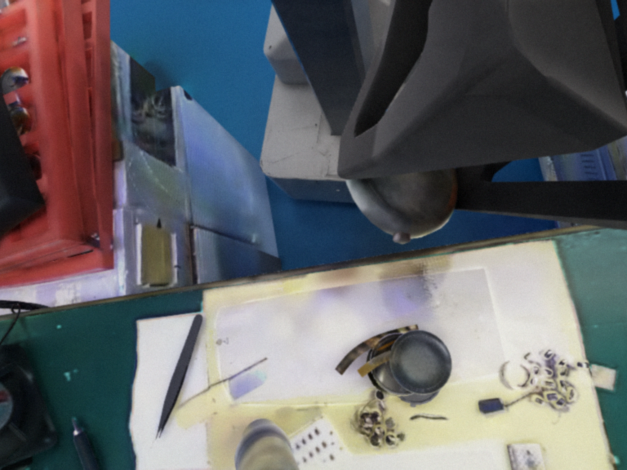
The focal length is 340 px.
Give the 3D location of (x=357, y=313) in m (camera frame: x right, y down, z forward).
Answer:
(0.041, 0.070, 0.304)

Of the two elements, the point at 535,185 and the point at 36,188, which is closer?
the point at 535,185

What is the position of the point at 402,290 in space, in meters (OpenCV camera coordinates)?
(0.079, 0.049, 0.297)

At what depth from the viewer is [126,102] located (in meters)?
0.710

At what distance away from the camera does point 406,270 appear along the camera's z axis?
30.0 cm

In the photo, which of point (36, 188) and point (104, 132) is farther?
point (104, 132)

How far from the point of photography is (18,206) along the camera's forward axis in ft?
1.436

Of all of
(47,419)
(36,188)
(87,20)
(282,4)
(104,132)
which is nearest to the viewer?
(47,419)

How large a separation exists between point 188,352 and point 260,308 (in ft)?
0.263

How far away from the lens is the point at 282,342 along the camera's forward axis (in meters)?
0.318

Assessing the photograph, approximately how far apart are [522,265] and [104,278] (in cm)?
54.6

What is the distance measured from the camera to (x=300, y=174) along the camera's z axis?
0.901 metres

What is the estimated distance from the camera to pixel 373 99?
0.090 metres

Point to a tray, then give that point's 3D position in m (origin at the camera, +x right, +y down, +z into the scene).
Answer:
(82, 151), at (-0.327, -0.119, 0.512)

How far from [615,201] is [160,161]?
684mm

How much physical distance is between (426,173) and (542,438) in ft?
0.840

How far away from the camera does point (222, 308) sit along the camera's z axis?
0.342 metres

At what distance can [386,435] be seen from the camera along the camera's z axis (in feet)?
0.912
